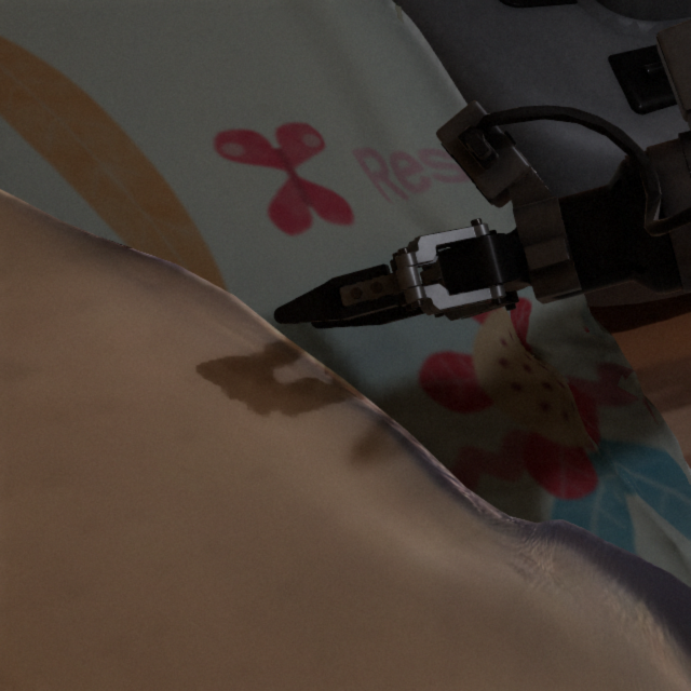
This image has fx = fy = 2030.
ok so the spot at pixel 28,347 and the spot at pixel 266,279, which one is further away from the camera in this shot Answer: spot at pixel 266,279
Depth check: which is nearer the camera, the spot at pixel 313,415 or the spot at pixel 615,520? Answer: spot at pixel 313,415
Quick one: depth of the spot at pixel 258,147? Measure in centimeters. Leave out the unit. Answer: 126.1
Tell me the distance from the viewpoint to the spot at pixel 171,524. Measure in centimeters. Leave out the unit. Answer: 97.2
